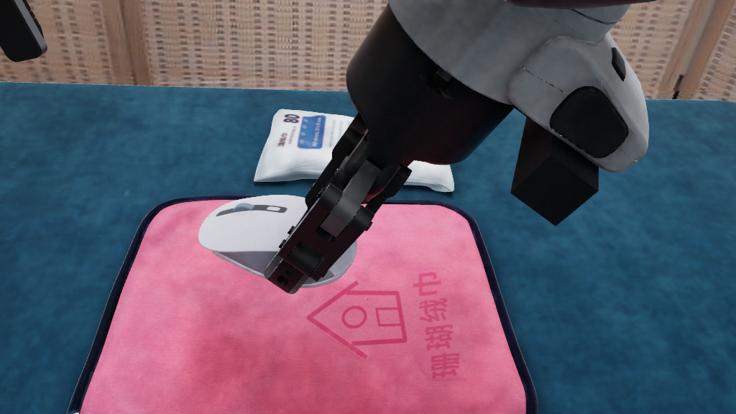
Query: Which is at less depth: pixel (299, 382) or pixel (415, 200)?
1. pixel (415, 200)
2. pixel (299, 382)
Result: 2. pixel (299, 382)
Query: What's the camera's distance to pixel (325, 44)?
1. 54.0 cm
2. 103.0 cm
3. 28.3 cm
Result: 2. 103.0 cm
Query: Give the depth of pixel (502, 304) relative to the camera.
1. 9.9 cm
2. 21.7 cm
3. 104.7 cm
4. 47.6 cm
Result: 4. 47.6 cm
Query: what is distance of pixel (72, 246) to the camera
1. 399.2 cm
2. 99.9 cm
3. 50.0 cm
4. 199.7 cm
Result: 3. 50.0 cm
Query: Please determine whether pixel (39, 300) is closer to the camera than pixel (616, 166).
1. No
2. Yes
Result: 1. No
Query: Distance from pixel (325, 44) to pixel (299, 382)?
1. 110.3 cm
2. 165.4 cm
3. 247.9 cm
4. 73.6 cm
Result: 4. 73.6 cm
Query: Please compute the straight-line distance between pixel (39, 300) and pixel (72, 246).
1. 6.0 cm
2. 11.6 cm
3. 3.1 cm
4. 1.6 cm
Result: 1. 6.0 cm
